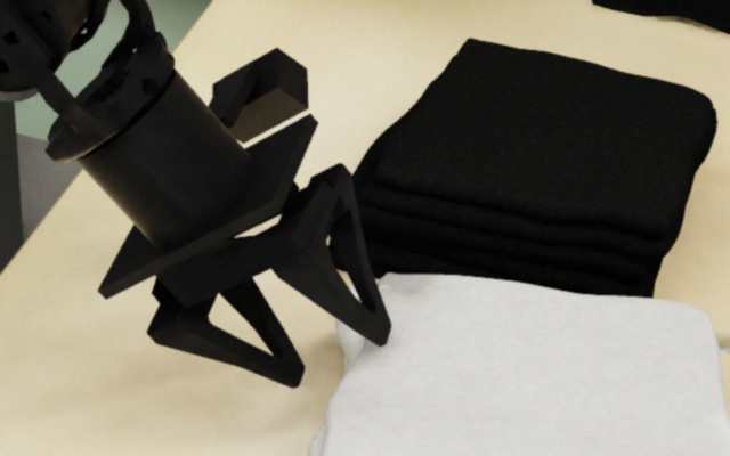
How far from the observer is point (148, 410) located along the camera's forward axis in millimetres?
773

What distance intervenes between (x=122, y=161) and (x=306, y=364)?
0.22m

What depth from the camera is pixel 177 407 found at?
0.78 metres

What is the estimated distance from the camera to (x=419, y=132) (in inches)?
33.61

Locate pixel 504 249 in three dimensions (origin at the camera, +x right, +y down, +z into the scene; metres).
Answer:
(0.075, 0.011, 0.821)

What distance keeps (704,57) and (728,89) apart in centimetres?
3.9

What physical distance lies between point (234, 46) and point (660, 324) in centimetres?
41.4

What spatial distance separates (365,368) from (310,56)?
1.220 ft

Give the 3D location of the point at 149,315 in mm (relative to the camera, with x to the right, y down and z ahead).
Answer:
(-116, 47, 826)

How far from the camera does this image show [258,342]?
818 mm

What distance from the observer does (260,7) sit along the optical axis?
3.514 feet

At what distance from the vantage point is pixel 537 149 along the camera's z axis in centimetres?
84.2

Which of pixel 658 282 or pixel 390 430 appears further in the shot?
pixel 658 282

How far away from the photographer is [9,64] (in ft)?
1.95

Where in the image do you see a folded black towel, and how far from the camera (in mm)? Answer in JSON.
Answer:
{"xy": [521, 161], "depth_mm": 834}

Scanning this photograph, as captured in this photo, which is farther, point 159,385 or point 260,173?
point 159,385

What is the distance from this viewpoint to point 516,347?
0.71 meters

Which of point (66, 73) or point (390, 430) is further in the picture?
point (66, 73)
